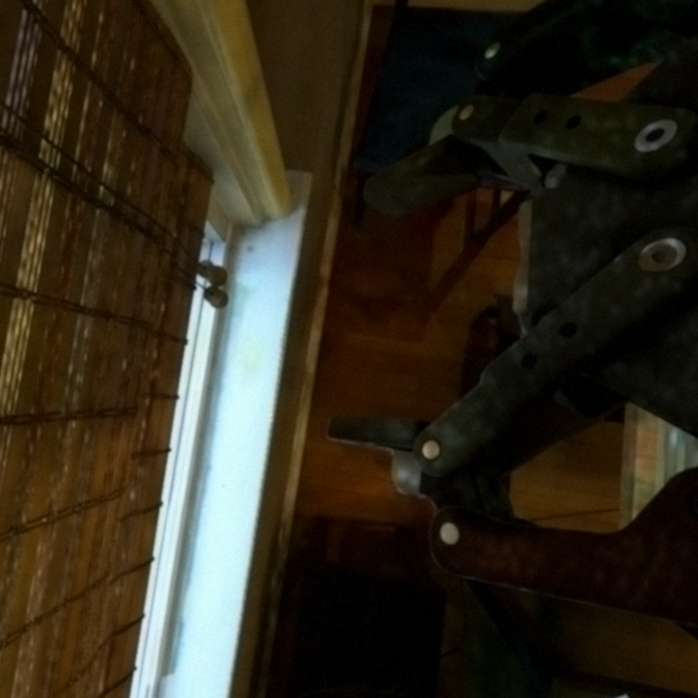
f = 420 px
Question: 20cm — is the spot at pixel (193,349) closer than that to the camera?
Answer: no

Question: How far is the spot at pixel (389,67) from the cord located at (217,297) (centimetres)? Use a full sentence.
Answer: The segment joining the spot at pixel (389,67) and the cord located at (217,297) has a length of 104cm.

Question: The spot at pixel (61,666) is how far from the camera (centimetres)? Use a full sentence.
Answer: From the viewpoint of this photo, the spot at pixel (61,666) is 19cm away.

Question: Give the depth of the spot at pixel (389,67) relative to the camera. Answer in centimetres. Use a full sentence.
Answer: From the viewpoint of this photo, the spot at pixel (389,67) is 112cm away.

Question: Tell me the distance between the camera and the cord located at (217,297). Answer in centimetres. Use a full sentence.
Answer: The range from the camera to the cord located at (217,297) is 34cm.

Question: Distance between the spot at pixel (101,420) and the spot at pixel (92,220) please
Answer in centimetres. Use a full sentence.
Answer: The real-world distance between the spot at pixel (101,420) and the spot at pixel (92,220) is approximately 10cm.

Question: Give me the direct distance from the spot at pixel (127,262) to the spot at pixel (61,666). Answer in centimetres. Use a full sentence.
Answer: From the spot at pixel (127,262) to the spot at pixel (61,666) it is 22cm.

